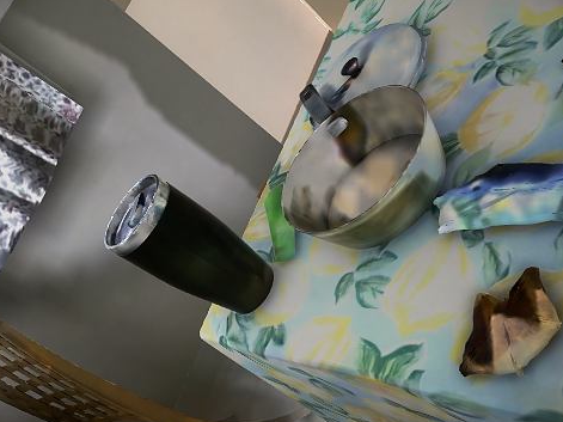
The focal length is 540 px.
Who's farther from the camera here, the saucepan at x=325, y=187 or the jagged brown scrap at x=513, y=338?
saucepan
For a two-finger grasp, how wide is the black tumbler at x=204, y=264? I need it in mm. Digits only.
84
I'm curious how long the black tumbler at x=204, y=264 is. I need it in mm. Digits only.
185
